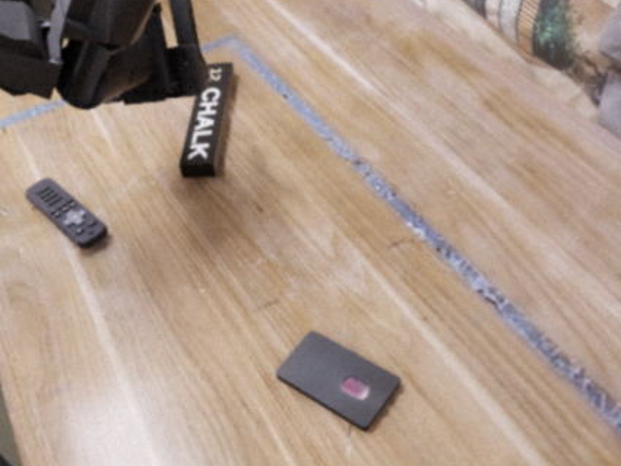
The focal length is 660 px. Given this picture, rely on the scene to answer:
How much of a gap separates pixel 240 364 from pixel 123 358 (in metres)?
0.120

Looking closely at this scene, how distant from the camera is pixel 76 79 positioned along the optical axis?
572mm

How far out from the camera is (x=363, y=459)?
56.1cm

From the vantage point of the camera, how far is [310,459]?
562 mm

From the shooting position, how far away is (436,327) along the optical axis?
652 millimetres

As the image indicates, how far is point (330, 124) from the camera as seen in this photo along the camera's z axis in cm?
88.0

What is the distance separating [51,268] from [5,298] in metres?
0.062

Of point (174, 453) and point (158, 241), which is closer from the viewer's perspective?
point (174, 453)

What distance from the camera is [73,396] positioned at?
614 millimetres

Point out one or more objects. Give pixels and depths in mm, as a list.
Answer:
- black tv remote (78, 218): 756 mm
- black card holder (367, 395): 594 mm
- black box (211, 117): 872 mm

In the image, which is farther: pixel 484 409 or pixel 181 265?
pixel 181 265

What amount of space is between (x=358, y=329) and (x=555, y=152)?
1.119ft

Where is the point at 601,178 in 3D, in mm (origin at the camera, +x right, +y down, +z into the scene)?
(318, -58, 782)

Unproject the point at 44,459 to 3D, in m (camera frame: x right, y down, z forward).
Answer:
(-0.243, 0.207, 0.569)

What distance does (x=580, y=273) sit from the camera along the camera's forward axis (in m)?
0.690

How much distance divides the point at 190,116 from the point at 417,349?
0.472 meters

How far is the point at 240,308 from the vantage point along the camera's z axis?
67.9 cm

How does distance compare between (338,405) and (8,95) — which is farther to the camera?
(8,95)
